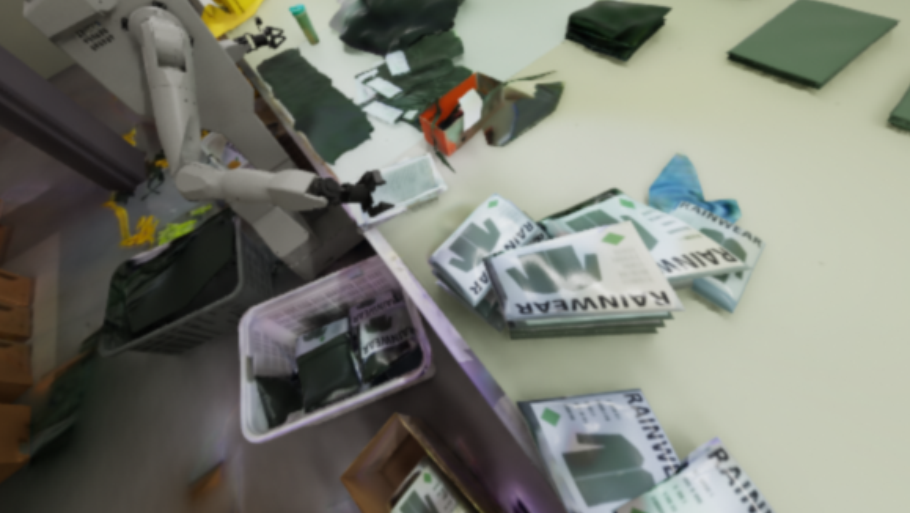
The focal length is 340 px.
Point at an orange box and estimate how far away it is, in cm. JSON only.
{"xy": [473, 117], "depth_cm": 115.7}
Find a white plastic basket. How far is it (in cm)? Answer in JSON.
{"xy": [280, 318], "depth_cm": 171.2}
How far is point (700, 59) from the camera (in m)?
1.22
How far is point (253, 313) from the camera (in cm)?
163.3
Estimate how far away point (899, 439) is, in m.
0.64
